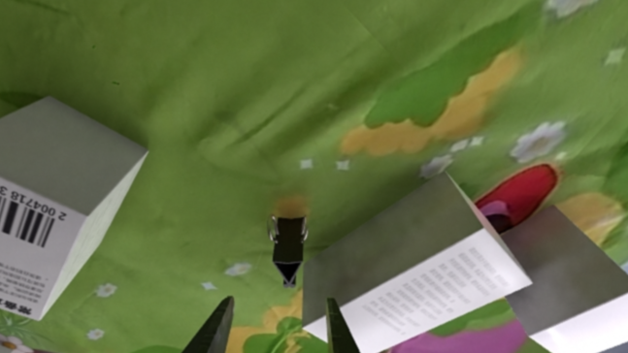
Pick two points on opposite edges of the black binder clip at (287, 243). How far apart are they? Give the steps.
Physical size ≈ 3.0 cm
Opposite edges: (287, 218), (287, 288)
Apparent size = 288 − 218 = 70 px
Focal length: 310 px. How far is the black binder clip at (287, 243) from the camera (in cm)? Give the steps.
Distance = focal length × physical size ÷ apparent size = 310 × 3.0 ÷ 70 = 13.3 cm
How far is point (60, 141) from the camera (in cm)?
10.0
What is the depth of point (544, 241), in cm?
13.0
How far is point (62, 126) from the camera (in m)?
0.104
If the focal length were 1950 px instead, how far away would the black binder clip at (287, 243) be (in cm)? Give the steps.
Distance = focal length × physical size ÷ apparent size = 1950 × 3.0 ÷ 70 = 83.6 cm
